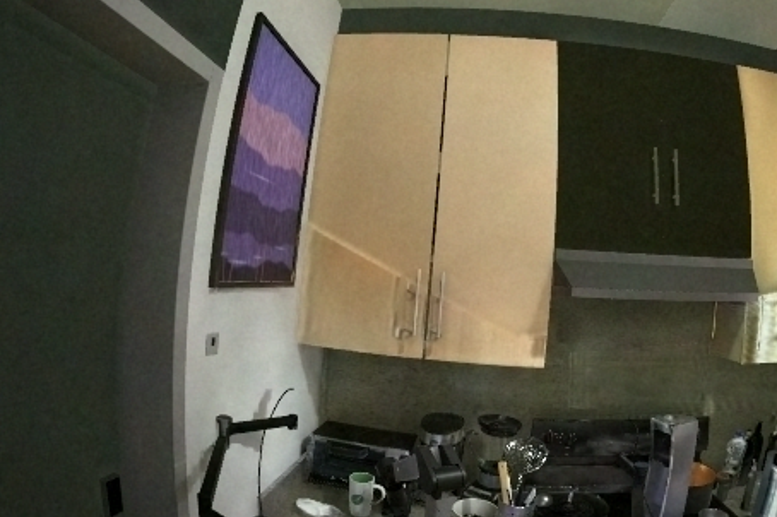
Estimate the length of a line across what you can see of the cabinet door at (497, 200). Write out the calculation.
Actual size: about 40.0 cm
Edges: (438, 196), (556, 205)
Apparent size = sqrt((556 - 438)^2 + (205 - 196)^2) = 118 px
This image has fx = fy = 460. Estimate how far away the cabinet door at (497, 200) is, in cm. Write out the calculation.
Distance = focal length * actual size / apparent size = 460 * 40.0 / 118 = 155.9 cm
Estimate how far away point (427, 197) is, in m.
1.540
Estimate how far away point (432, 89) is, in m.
1.591
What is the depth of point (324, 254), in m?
1.553
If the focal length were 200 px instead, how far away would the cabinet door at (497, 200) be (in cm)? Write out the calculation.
Distance = focal length * actual size / apparent size = 200 * 40.0 / 118 = 67.8 cm
